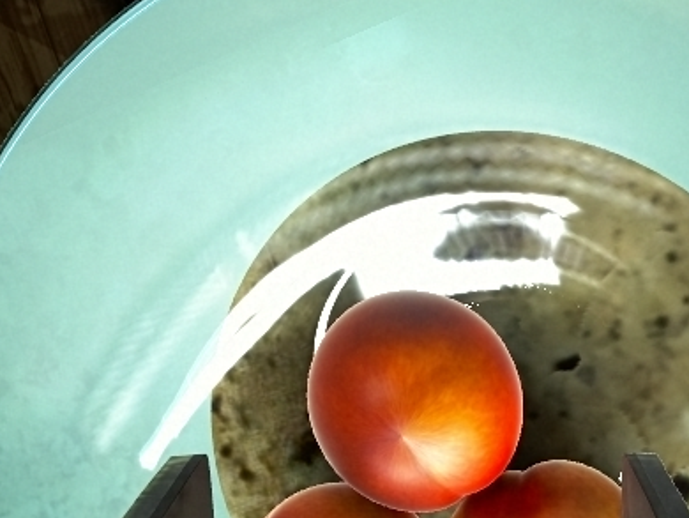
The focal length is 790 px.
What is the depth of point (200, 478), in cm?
16.1
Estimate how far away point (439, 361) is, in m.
0.22
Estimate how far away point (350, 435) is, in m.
0.22
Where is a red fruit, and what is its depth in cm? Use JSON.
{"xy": [391, 372], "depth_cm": 22.1}
